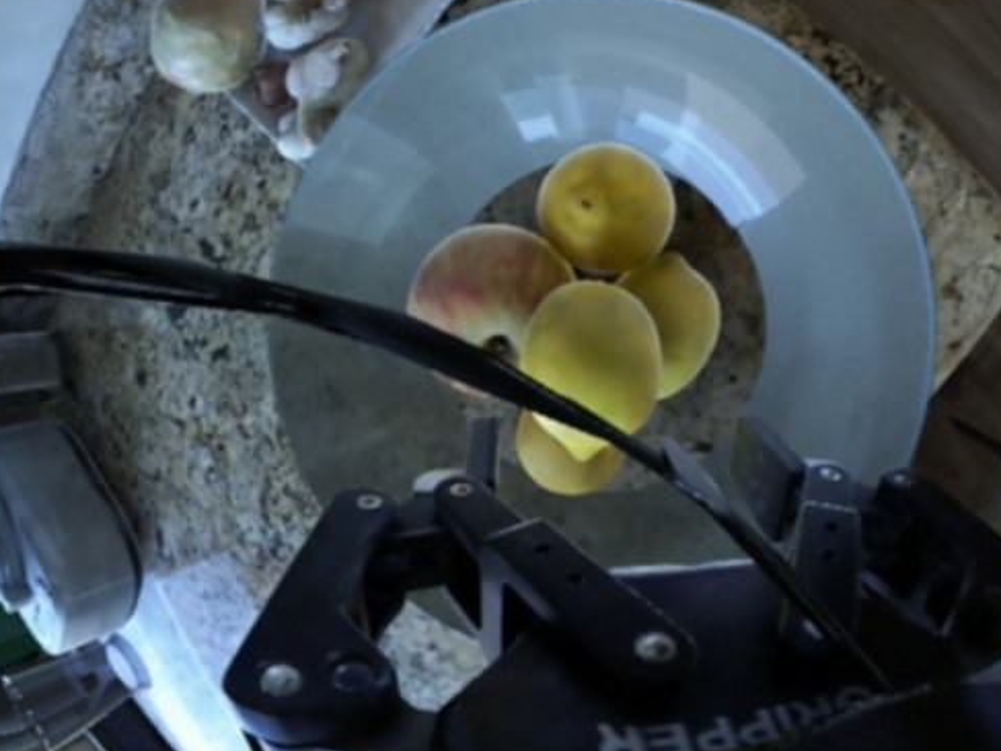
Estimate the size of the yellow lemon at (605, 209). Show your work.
Actual size ≈ 5.9 cm
Edges: (559, 162), (653, 257)
Size in pixels = sqrt((653 - 559)^2 + (257 - 162)^2) = 134 px
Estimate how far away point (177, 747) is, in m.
0.516
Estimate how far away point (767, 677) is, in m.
0.060
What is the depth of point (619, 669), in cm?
6.0
